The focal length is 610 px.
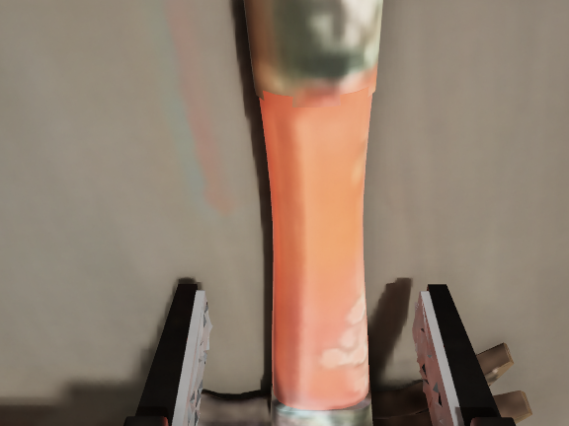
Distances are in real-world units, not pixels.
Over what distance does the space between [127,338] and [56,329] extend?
0.020 m

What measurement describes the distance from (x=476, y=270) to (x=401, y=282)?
20mm

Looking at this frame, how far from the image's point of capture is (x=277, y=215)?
13.0 cm

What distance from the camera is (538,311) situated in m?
0.170

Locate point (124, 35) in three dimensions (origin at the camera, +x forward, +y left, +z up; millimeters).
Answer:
(126, 33, 36)

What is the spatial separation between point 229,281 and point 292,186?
52mm

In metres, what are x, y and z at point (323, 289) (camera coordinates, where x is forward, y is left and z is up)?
(0.139, -0.009, -0.018)

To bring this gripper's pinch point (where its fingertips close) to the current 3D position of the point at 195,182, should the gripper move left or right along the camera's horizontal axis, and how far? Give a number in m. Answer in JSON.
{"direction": "left", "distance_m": 0.028}

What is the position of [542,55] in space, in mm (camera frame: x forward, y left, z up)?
(127, -54, 33)

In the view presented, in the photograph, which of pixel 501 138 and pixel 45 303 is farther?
pixel 45 303

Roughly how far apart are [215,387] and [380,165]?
0.093m

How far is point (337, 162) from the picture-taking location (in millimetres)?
118

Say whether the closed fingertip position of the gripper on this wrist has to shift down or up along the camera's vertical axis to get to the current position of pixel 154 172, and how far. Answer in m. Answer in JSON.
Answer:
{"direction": "up", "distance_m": 0.033}

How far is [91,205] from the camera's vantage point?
15.1cm

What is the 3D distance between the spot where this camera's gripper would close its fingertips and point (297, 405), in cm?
3.3

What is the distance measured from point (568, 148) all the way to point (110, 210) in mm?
110

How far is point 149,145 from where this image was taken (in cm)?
14.1

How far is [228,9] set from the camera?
122mm

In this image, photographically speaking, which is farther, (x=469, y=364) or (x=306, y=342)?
(x=306, y=342)

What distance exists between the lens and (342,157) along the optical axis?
118mm

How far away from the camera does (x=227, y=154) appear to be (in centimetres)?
14.2

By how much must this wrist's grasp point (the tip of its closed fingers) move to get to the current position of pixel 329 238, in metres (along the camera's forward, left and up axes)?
(-0.016, -0.003, 0.018)

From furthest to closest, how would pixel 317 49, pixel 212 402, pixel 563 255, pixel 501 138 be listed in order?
pixel 212 402
pixel 563 255
pixel 501 138
pixel 317 49

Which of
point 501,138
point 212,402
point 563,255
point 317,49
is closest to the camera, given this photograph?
point 317,49

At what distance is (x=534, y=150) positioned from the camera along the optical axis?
0.140 m

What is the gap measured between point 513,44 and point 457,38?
0.038 feet
